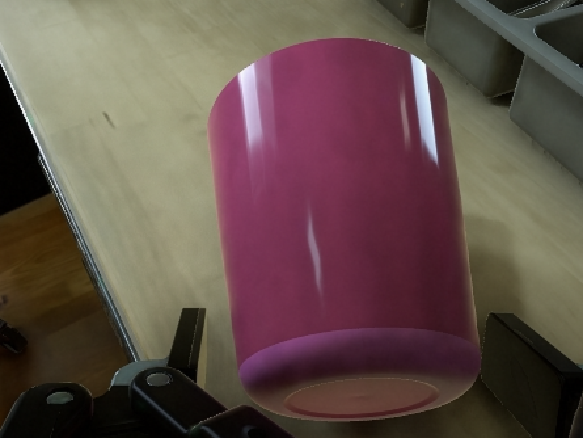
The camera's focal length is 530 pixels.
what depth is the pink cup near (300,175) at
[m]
0.13m
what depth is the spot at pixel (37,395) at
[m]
0.10m
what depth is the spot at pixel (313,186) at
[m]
0.12m
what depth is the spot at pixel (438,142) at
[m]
0.14m
